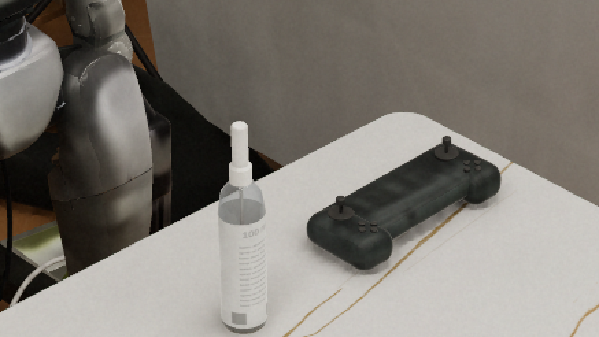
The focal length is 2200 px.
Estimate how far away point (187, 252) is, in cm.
217.5
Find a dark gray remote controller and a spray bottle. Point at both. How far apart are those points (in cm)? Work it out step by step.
Dark gray remote controller: pixel (355, 226), depth ~ 215.5 cm
Spray bottle: pixel (246, 234), depth ~ 200.3 cm
Offset across the image ~ 9.4 cm
Depth offset = 215.5 - 200.3 = 15.2 cm
Total distance = sqrt(offset across the image**2 + depth offset**2) = sqrt(9.4**2 + 15.2**2) = 17.9 cm
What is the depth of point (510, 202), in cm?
226.5
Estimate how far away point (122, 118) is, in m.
2.29
